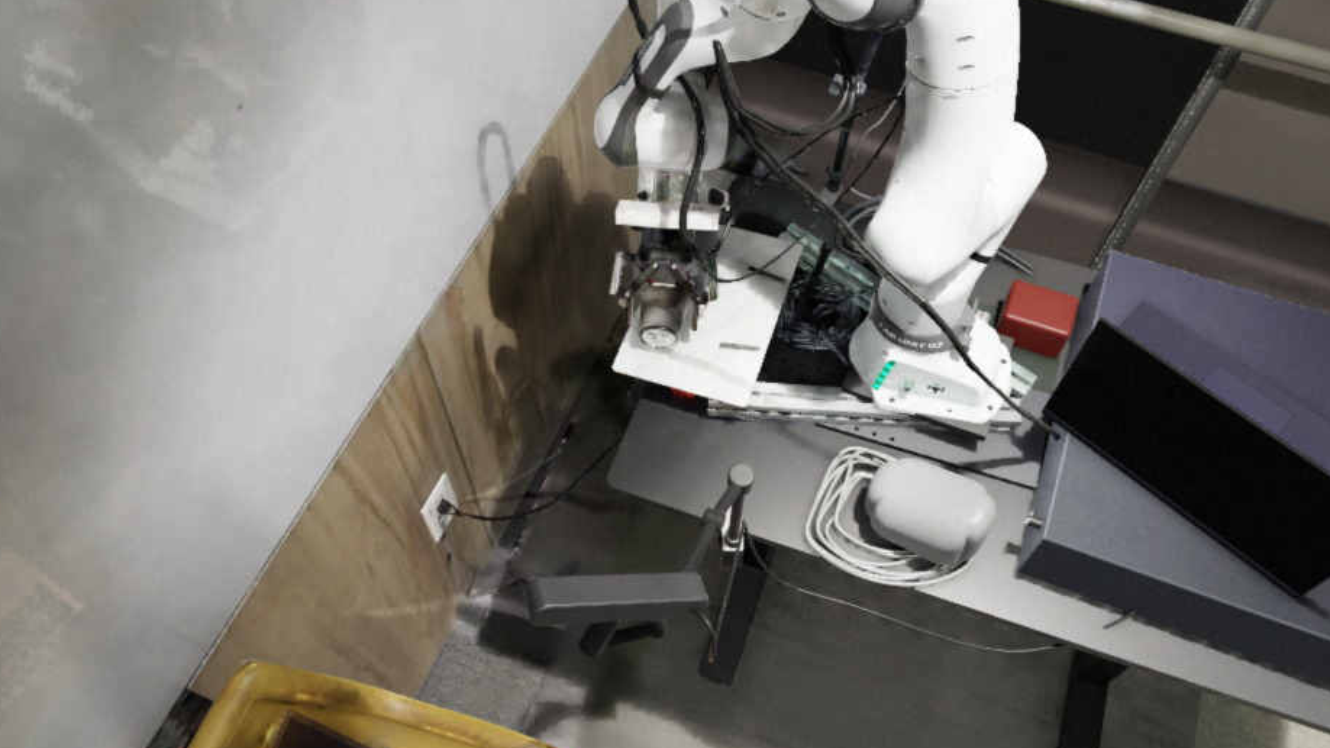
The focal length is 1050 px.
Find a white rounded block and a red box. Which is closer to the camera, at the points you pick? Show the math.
White rounded block: pixel (896, 493), depth ~ 134.5 cm
Red box: pixel (1027, 315), depth ~ 150.1 cm
Compare the depths: 134.5 < 150.1
Answer: white rounded block
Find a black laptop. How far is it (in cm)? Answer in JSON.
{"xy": [1223, 474], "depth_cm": 119.2}
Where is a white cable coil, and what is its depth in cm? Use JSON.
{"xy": [862, 570], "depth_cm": 138.4}
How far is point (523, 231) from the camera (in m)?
1.862
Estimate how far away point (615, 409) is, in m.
2.542
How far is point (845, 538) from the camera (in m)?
1.414
